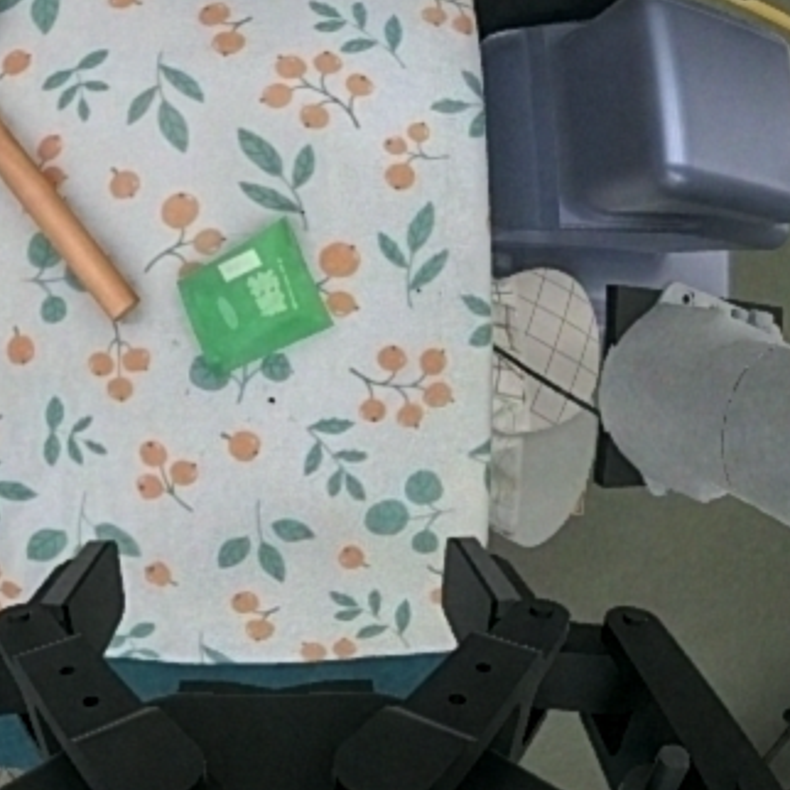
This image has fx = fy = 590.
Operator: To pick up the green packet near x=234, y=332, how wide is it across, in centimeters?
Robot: Approximately 9.3 cm.
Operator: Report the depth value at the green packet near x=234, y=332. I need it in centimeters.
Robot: Maybe 41.3 cm.
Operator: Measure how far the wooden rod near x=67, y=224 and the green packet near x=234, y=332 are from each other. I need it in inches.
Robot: It's about 5.8 in.
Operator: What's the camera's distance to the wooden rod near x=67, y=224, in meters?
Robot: Maybe 0.368 m.
